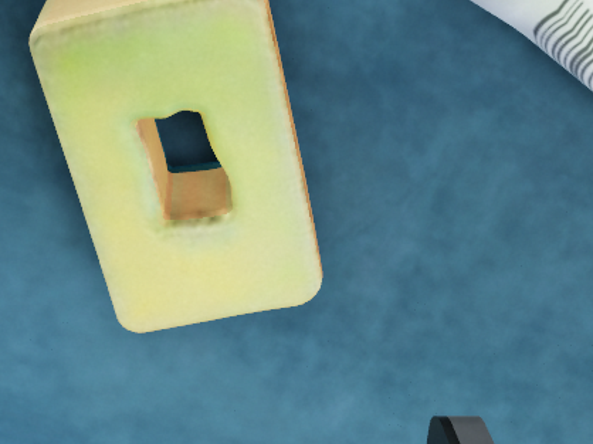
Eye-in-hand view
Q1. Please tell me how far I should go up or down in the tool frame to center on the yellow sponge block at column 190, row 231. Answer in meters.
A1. 0.03 down

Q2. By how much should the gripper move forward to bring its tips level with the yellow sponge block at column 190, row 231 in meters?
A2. 0.12

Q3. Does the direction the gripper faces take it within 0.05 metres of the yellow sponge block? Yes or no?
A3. Yes.

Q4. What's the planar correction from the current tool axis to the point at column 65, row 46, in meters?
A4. 0.03 left and 0.03 up

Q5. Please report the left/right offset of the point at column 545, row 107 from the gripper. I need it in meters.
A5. 0.13 right

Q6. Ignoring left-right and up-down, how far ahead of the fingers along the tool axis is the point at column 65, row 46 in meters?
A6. 0.12

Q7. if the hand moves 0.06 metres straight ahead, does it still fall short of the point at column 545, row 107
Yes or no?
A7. Yes.

